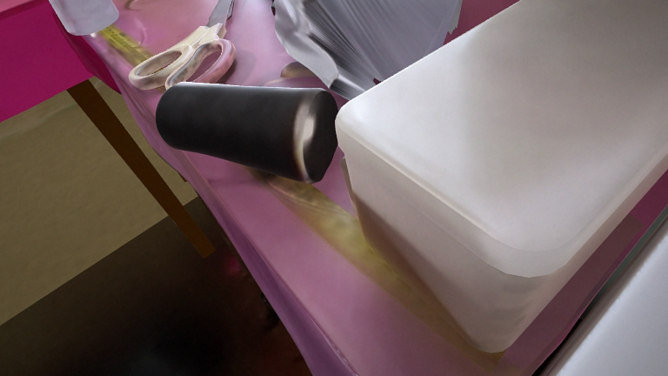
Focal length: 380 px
camera distance: the black thread cone seen at x=306, y=151 less than the cream handled scissors seen at x=185, y=62? Yes or no?

Yes

How much distance lies between the black thread cone seen at x=306, y=151 and pixel x=376, y=165, point to point? (in centimeters)

That's roughly 7.0cm.

Which is farther from the spot the photo was taken from, pixel x=540, y=5 or pixel x=376, y=162?

Pixel x=540, y=5 is further away.

Is it the case that pixel x=378, y=103 lies farther from the camera than pixel x=562, y=188? Yes or no?

Yes

For my depth test, please say which of pixel x=366, y=3 and pixel x=376, y=165 is the farther object.

The farther one is pixel x=366, y=3.

In this picture, how far from the camera is pixel x=453, y=255? (in centimeters)

About 10.7cm from the camera.

Q: distance between the cream handled scissors seen at x=185, y=62 and pixel x=540, y=5? (in centimeters)

~25.5cm

